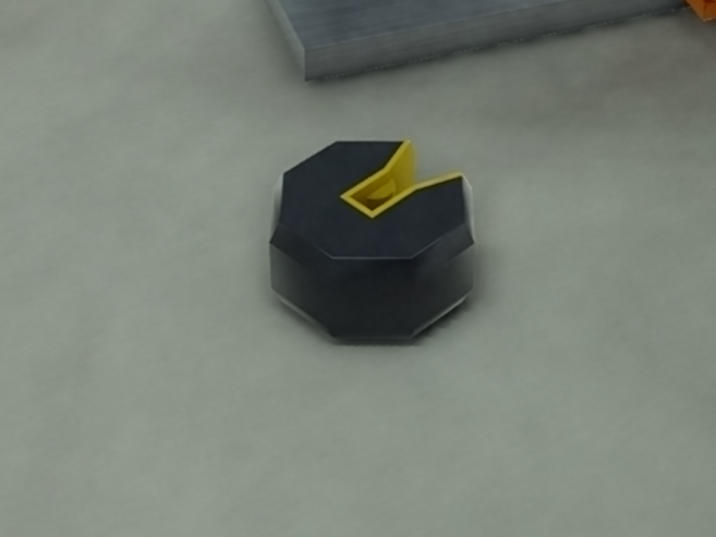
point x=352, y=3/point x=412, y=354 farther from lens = point x=352, y=3
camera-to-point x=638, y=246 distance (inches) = 12.5
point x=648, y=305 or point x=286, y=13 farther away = point x=286, y=13
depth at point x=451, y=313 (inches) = 12.0
